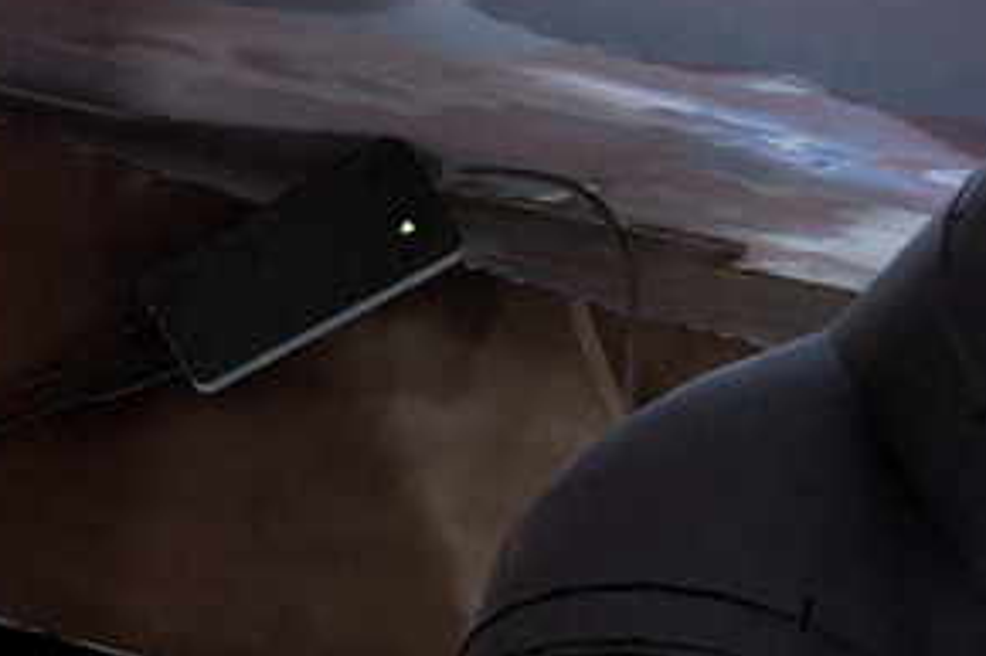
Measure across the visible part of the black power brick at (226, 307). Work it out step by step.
Actual span ≈ 14.2 cm
Edges: (34, 418), (434, 189)
Span in pixels = √((434 - 34)² + (418 - 189)²) = 461 px
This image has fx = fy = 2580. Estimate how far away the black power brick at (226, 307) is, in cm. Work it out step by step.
Distance = focal length × actual span / span in pixels = 2580 × 14.2 / 461 = 79.5 cm
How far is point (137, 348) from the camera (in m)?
0.79
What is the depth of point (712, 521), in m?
0.38
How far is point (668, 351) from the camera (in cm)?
82.4
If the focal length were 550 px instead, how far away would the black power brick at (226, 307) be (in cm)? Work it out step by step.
Distance = focal length × actual span / span in pixels = 550 × 14.2 / 461 = 16.9 cm
